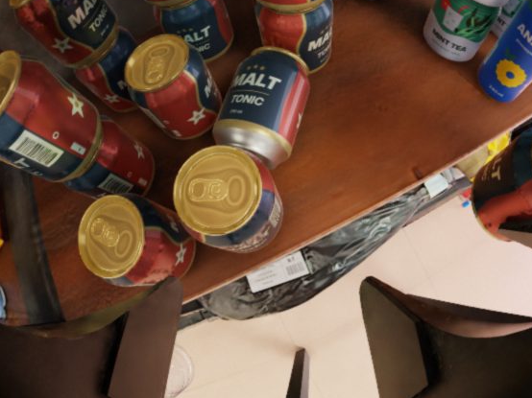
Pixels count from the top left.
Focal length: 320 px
> my fingertips and the red blue can at x=271, y=121: how far apart?
a: 235 mm
b: 123 mm
b
> What's the depth to pixel x=121, y=248?
a: 348 mm
b: 183 mm
c: 1249 mm
d: 659 mm
b
> How far would my fingertips travel in a straight line to get to pixel x=227, y=200?
a: 247 mm
b: 496 mm
c: 123 mm
d: 62 mm
d
> The gripper must shift which way to line up with pixel x=121, y=248, left or right?
a: right
b: left
b
> Still short of pixel x=244, y=127 after the jaws advance 200 mm straight ahead?
a: Yes
b: No
b
